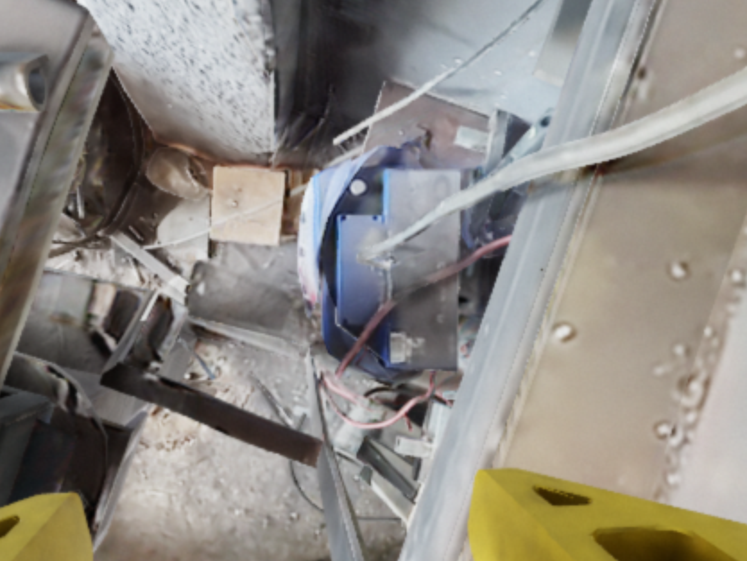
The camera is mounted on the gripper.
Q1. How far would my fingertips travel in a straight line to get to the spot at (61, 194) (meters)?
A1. 0.267 m.

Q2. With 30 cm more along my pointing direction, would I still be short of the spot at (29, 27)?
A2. No.

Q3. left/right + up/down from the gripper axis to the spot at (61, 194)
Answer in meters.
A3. 0.101 m to the left, 0.032 m down.

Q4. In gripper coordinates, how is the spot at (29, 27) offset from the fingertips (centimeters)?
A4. 9.8 cm to the left, 4.4 cm up, 23.5 cm forward.

